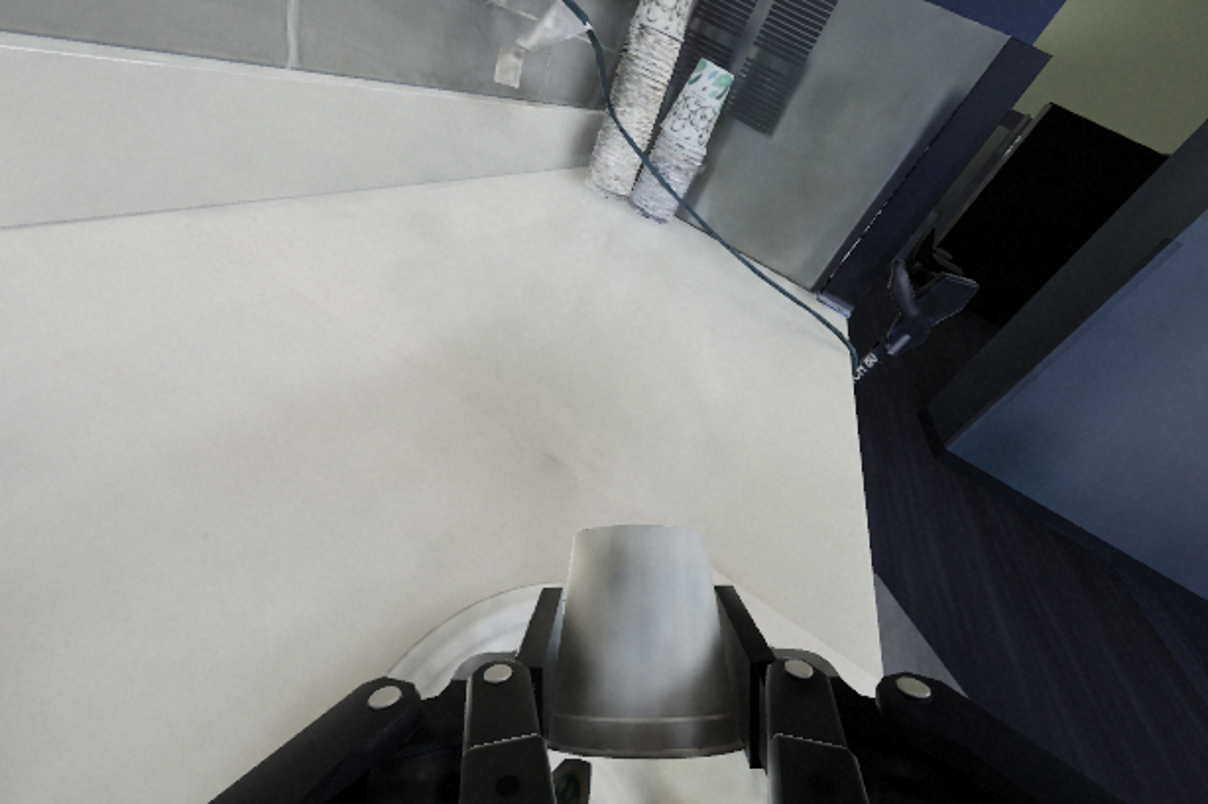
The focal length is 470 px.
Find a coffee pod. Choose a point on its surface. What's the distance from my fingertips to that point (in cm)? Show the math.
Where the fingertips would meet: pixel (638, 619), depth ≈ 13.5 cm
Coffee pod: pixel (646, 594), depth ≈ 10.9 cm
Ahead = object depth − fingertip depth = 10.9 − 13.5 = -2.6 cm
Right of the fingertips ≈ 0.1 cm
Down from the fingertips ≈ -2.0 cm
Distance = √(ahead² + right² + down²) = √((-2.6)² + 0.1² + (-2.0)²) = 3.3 cm
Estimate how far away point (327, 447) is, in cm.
25.6
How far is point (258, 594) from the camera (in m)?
0.193
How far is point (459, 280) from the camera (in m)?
0.439
